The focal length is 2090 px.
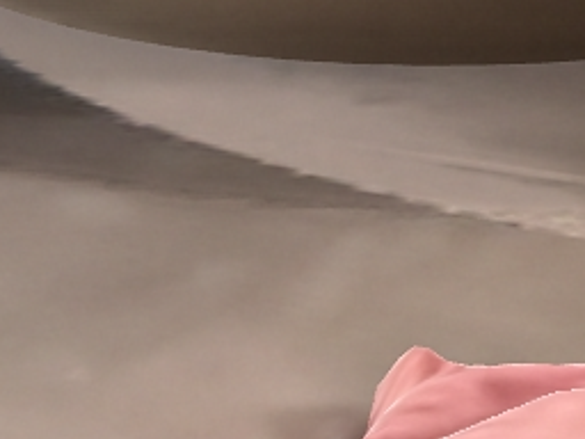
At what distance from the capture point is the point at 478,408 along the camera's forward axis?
0.186m

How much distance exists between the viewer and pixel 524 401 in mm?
185

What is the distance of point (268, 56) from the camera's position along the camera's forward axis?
323 mm

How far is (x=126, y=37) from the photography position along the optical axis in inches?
13.08
